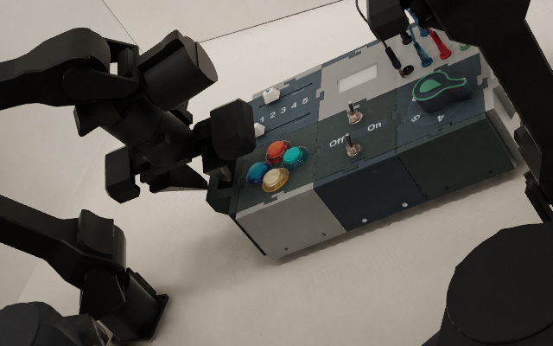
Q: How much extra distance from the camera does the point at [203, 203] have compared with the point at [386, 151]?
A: 0.29 m
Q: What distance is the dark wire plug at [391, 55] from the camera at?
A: 1.22 m
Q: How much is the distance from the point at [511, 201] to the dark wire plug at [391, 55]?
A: 0.21 m
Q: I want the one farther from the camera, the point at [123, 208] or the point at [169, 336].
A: the point at [123, 208]
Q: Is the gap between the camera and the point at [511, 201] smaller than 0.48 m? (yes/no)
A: no
